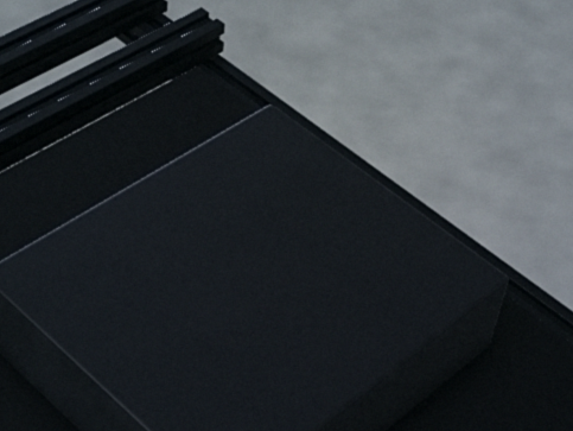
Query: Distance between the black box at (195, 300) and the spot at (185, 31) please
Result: 34.5 cm
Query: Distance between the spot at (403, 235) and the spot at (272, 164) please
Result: 11.0 cm
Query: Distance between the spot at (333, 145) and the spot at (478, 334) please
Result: 24.1 cm
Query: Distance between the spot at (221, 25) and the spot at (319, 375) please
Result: 40.9 cm
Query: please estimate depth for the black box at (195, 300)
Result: 86.6 cm
